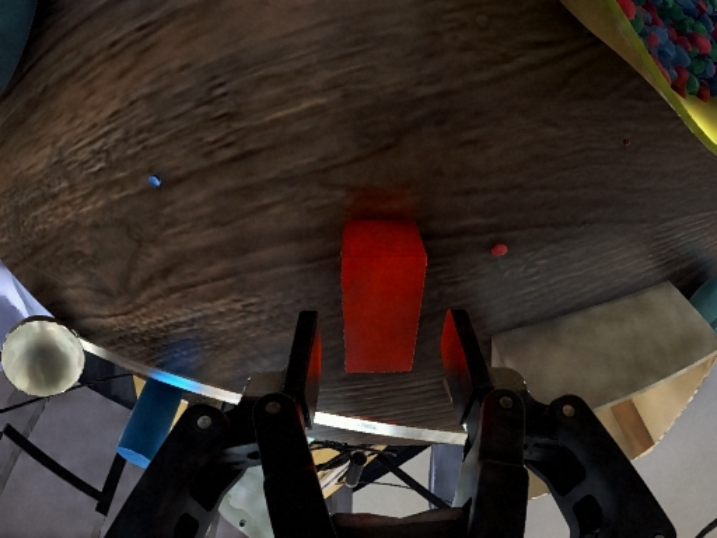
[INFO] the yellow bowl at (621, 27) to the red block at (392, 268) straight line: 96mm.
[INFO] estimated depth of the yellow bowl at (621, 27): 39mm.
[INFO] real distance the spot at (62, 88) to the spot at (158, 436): 201mm.
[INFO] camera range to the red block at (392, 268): 114mm.
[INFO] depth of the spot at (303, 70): 104mm.
